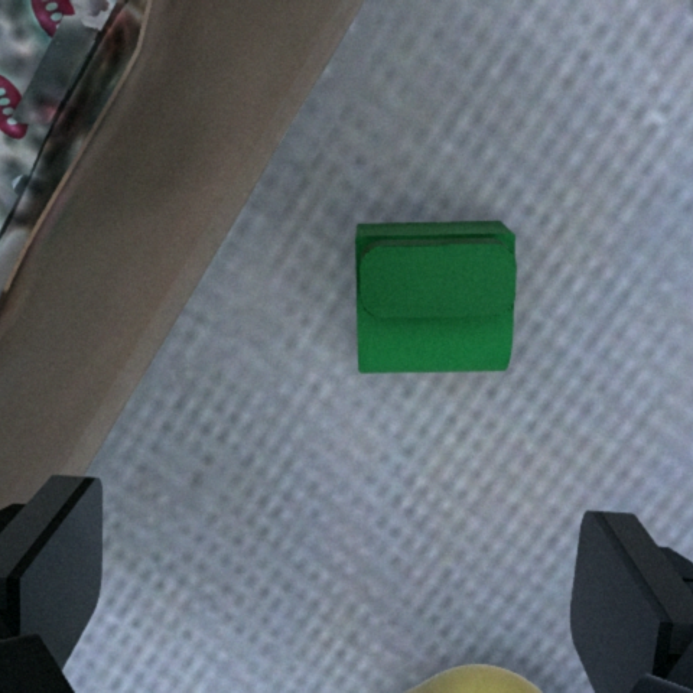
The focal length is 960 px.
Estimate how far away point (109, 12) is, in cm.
31.4
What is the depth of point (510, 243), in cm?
37.3
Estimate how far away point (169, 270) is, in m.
0.272
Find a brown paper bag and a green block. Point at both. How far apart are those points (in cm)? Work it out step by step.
Brown paper bag: at (169, 207), depth ≈ 22.6 cm
Green block: at (422, 280), depth ≈ 36.1 cm
Gap across the image ≈ 7.1 cm
Depth gap = 36.1 - 22.6 = 13.5 cm
Straight-line distance = sqrt(gap across the image^2 + depth gap^2) = sqrt(7.1^2 + 13.5^2) = 15.3 cm
